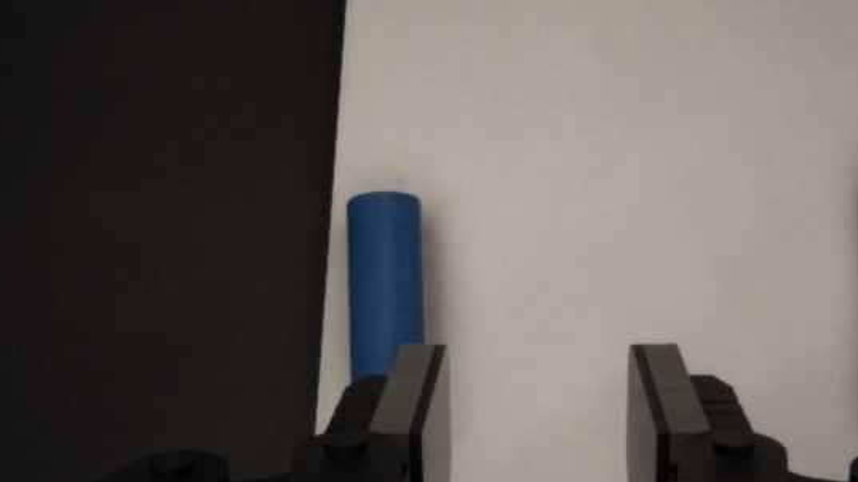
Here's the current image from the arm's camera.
So is pixel (x=689, y=23) closer to the fingertips, or pixel (x=333, y=380)?
pixel (x=333, y=380)
